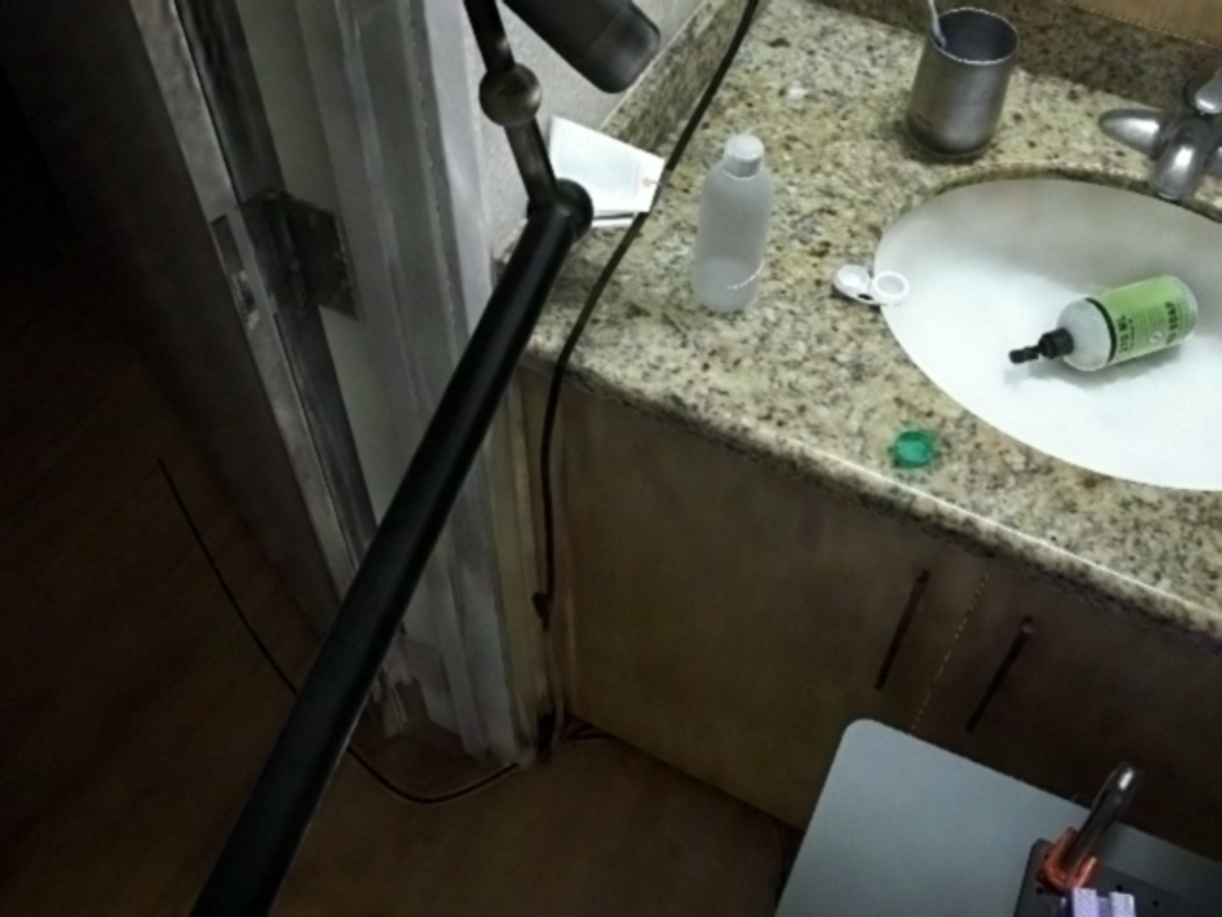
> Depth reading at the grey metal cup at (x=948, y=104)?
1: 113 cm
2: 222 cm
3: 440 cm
1
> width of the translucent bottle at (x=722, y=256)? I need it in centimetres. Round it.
6 cm
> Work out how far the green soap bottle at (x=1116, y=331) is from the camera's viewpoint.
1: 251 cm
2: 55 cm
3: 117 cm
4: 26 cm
3
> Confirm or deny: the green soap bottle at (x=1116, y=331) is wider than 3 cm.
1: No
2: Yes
2
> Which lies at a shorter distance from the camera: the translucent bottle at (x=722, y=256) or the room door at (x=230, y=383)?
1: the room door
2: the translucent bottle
2
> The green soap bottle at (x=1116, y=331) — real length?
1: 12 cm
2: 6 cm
1
